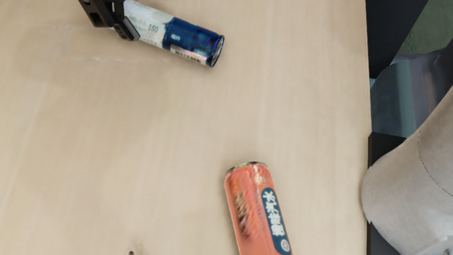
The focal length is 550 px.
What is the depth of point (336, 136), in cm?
72.3
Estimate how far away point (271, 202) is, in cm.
60.5
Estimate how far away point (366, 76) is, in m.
0.782
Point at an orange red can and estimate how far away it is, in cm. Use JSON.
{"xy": [266, 242], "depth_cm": 57.7}
